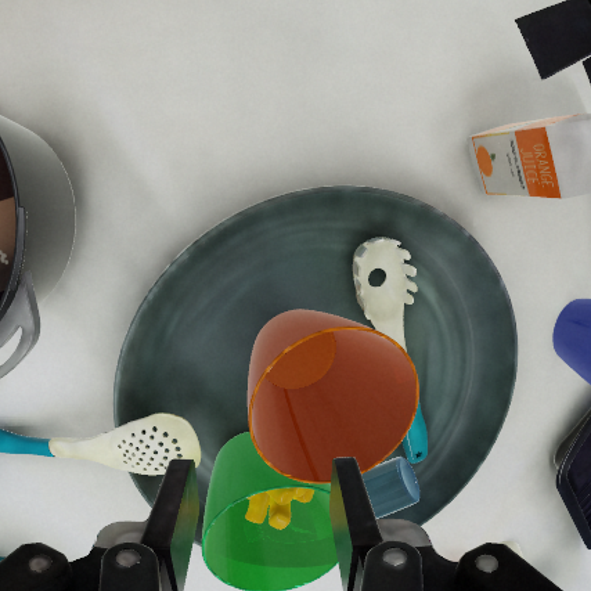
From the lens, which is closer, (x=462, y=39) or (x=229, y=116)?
(x=229, y=116)

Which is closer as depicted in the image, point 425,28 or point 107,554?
point 107,554

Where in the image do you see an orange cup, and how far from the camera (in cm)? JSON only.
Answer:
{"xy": [321, 373], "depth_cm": 26.9}

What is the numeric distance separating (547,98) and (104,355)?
1.161 feet

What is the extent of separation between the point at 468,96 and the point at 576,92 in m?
0.115

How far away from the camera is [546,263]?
0.306 meters

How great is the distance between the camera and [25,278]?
15.0cm

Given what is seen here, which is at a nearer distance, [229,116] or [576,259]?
[229,116]

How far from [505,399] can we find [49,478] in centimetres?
31.4

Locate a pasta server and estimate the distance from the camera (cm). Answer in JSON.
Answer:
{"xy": [379, 309], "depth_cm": 26.7}

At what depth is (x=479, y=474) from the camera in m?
0.339

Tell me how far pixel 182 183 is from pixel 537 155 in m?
0.196

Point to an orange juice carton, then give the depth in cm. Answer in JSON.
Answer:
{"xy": [529, 166], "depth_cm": 21.9}

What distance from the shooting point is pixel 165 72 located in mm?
217

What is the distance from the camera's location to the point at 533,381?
0.329m

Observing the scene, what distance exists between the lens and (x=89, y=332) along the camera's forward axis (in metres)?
0.240

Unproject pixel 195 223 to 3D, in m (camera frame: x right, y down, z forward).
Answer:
(-0.055, -0.040, 0.241)

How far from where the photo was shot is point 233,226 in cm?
22.5

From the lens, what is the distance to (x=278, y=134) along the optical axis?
0.787ft

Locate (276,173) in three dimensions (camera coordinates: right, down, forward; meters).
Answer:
(-0.011, -0.068, 0.245)
